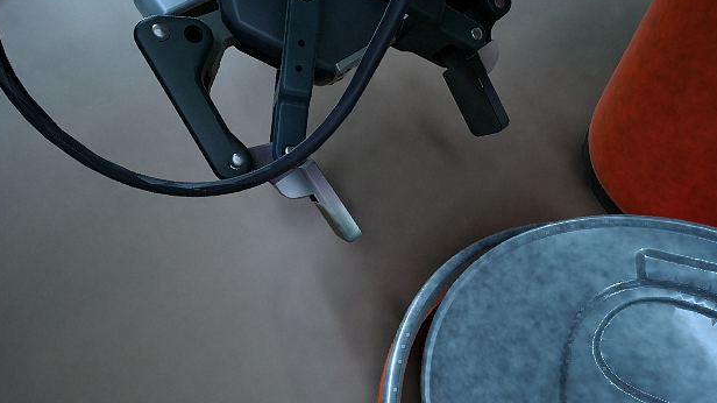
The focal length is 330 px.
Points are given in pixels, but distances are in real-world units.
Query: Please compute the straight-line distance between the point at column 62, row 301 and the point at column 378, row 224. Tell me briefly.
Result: My estimate is 22.3cm.
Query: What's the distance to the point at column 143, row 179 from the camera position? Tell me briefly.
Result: Its depth is about 10.4cm.
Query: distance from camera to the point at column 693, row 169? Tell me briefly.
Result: Estimated at 14.6cm.
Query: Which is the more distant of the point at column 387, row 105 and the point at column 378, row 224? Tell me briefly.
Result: the point at column 387, row 105
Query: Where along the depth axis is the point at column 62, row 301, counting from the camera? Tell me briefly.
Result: Close to 22.8cm.
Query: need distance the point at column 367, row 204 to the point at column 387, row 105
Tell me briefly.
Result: Just about 11.3cm.
